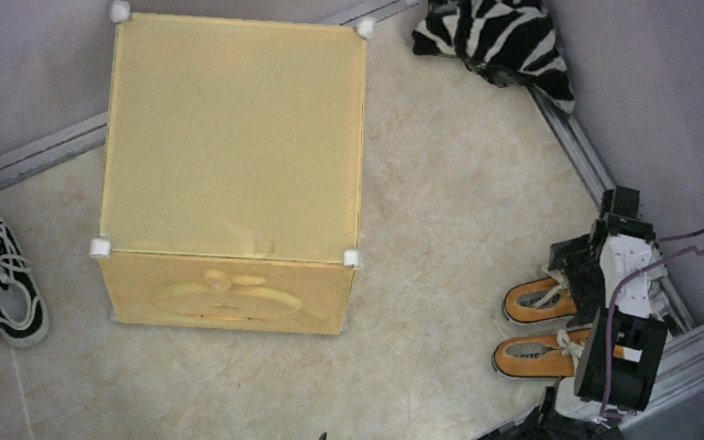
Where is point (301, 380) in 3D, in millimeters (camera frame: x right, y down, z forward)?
(-79, 252, 2209)

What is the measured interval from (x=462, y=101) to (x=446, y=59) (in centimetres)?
8.2

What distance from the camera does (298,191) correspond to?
1.93 metres

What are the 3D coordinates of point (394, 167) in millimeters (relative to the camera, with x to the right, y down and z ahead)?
(70, -87, 2337)

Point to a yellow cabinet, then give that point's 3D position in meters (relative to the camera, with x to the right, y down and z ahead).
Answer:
(232, 108), at (-0.167, -0.156, 1.963)

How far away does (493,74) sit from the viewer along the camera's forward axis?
2.39 metres

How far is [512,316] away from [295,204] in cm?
48.7

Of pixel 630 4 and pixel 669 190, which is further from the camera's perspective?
pixel 669 190

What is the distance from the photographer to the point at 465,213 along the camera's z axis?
2319mm

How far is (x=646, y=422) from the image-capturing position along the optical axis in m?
2.23

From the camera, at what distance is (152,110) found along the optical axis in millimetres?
1954

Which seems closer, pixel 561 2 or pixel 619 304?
pixel 619 304

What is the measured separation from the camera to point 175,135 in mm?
1944

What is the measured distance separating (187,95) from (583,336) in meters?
0.74

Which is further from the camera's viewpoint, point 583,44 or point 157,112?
point 583,44

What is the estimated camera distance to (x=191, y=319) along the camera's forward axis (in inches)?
85.43

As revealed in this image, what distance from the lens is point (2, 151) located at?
7.496ft

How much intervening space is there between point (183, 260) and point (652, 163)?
80.9cm
